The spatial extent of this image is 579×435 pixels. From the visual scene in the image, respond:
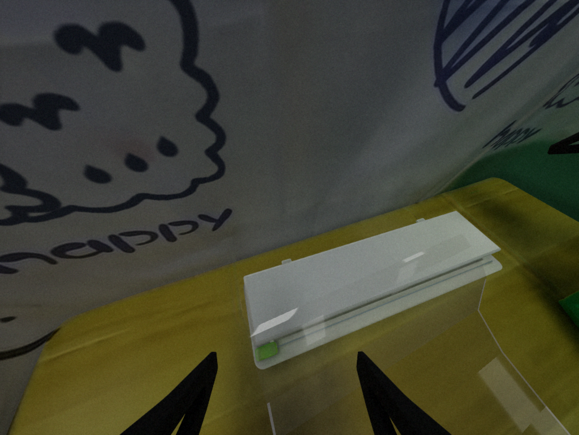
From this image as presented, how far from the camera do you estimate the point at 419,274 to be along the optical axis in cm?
20.5

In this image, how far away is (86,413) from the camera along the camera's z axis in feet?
0.65

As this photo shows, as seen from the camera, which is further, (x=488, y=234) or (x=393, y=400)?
(x=488, y=234)

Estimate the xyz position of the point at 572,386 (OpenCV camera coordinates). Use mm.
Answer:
(364, 216, 216)

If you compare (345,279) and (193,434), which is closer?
(193,434)

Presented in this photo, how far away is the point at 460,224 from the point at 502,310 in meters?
0.16

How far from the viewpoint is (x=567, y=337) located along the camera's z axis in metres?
0.25

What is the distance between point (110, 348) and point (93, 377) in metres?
0.03

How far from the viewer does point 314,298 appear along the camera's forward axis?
18.8cm

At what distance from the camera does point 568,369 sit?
0.739 feet

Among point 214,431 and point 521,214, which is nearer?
point 214,431

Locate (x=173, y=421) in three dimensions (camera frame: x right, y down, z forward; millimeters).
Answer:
(-47, 83, 68)

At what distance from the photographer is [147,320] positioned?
10.05 inches

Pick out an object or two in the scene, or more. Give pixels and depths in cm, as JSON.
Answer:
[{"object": "white box", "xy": [280, 293], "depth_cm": 19.1}]

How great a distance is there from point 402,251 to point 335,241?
0.13 meters

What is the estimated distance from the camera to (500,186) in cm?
43.7

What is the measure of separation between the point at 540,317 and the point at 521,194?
12.89 inches

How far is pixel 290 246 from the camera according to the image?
13.05 inches
